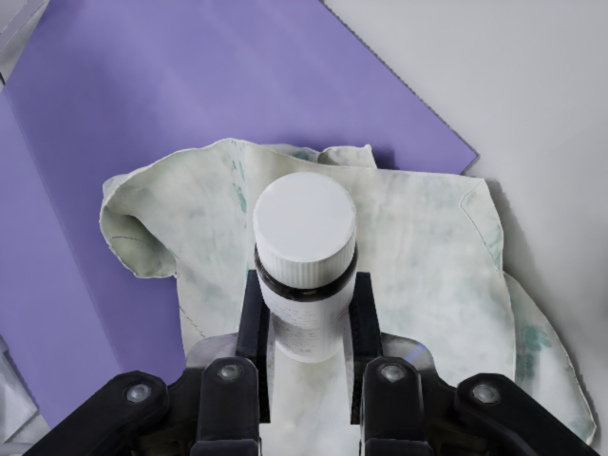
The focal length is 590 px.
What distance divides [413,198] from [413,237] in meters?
0.018

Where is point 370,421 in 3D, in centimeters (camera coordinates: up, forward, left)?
(-3.7, 11.4, -1.3)

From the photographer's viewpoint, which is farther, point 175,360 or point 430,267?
point 175,360

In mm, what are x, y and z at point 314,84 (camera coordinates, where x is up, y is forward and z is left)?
(71, 295, -5)

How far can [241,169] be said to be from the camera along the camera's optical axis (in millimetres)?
272

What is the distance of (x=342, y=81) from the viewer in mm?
288

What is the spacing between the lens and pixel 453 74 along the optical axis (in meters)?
0.268

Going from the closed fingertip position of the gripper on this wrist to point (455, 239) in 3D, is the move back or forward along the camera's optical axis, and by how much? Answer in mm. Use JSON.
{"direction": "forward", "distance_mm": 96}

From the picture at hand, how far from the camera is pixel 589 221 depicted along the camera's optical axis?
0.817 feet

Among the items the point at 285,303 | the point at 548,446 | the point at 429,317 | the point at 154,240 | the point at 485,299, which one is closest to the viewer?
the point at 548,446

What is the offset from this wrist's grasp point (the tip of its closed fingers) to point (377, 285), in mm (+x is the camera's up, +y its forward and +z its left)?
(-7, 112, -34)

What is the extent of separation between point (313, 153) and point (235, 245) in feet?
0.212

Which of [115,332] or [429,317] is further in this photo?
[115,332]

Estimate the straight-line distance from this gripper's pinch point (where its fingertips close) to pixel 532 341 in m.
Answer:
0.132

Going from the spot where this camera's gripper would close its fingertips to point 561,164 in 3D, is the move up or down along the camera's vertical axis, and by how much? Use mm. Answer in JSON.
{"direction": "up", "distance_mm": 47}

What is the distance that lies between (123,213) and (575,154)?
0.742ft

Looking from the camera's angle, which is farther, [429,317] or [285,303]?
[429,317]

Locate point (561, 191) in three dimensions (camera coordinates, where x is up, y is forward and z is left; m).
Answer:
(0.016, 0.253, -0.110)

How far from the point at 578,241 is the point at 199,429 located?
19.7 centimetres

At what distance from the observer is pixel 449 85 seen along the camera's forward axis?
10.59 inches

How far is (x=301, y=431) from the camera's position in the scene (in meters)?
0.281

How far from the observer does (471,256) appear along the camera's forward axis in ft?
0.849

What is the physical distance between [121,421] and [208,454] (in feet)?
0.073

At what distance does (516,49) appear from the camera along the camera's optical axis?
0.255m

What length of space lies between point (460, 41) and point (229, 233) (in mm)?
146

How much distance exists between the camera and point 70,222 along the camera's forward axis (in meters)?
0.379

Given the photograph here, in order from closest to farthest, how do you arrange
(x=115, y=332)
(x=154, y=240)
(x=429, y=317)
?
(x=429, y=317) < (x=154, y=240) < (x=115, y=332)
